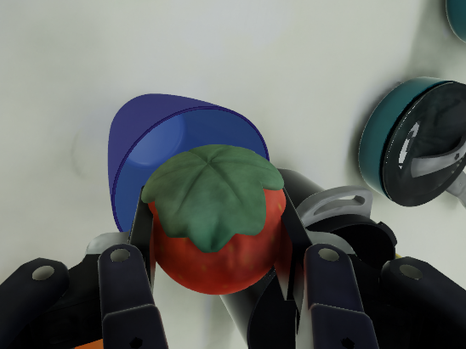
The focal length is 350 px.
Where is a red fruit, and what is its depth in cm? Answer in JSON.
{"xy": [194, 244], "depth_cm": 10.5}
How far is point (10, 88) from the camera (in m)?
0.19
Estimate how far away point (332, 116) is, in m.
0.29
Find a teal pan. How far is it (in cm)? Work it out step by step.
Position in the image: (428, 164)
Edge pixels: (397, 203), (465, 84)
Apparent size = sqrt((465 - 397)^2 + (203 - 84)^2) = 137 px
True size: about 11.1 cm
Distance from the camera = focal length * true size / apparent size = 350 * 11.1 / 137 = 28.4 cm
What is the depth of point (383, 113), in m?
0.29
